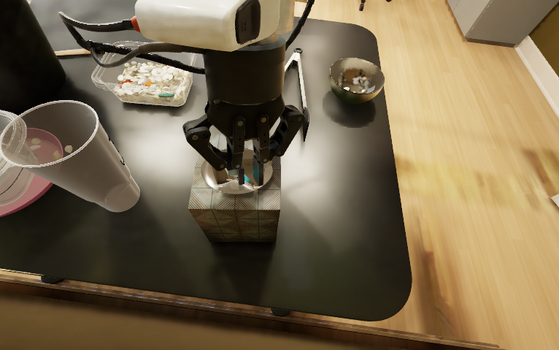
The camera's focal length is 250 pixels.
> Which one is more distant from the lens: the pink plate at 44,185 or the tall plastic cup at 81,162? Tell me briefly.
the pink plate
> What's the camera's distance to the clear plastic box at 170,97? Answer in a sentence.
It's roughly 51.6 cm from the lens.
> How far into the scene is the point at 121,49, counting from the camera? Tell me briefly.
30.6 cm or so.
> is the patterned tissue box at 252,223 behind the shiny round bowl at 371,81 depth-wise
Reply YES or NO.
NO
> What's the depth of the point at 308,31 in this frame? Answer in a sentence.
I'd estimate 73.5 cm.
